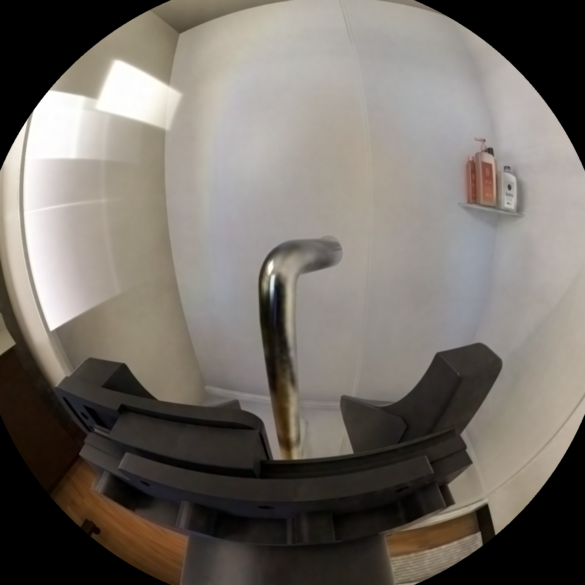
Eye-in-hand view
> Distance of the spot at (261, 308) from the lens?
A: 0.225 metres
B: 0.105 metres
C: 0.049 metres
B
> From the viewpoint of this shot, is the spot at (296, 347) under 0.18 metres away?
A: Yes
B: No
A
> Along the camera's depth axis, how much farther is the spot at (371, 449) than the spot at (82, 369)?
A: 0.042 metres
B: 0.021 metres
A
> Compute the depth of the spot at (138, 461) in camera coordinates.
A: 0.021 metres
B: 0.002 metres
C: 0.009 metres
D: 0.004 metres
A
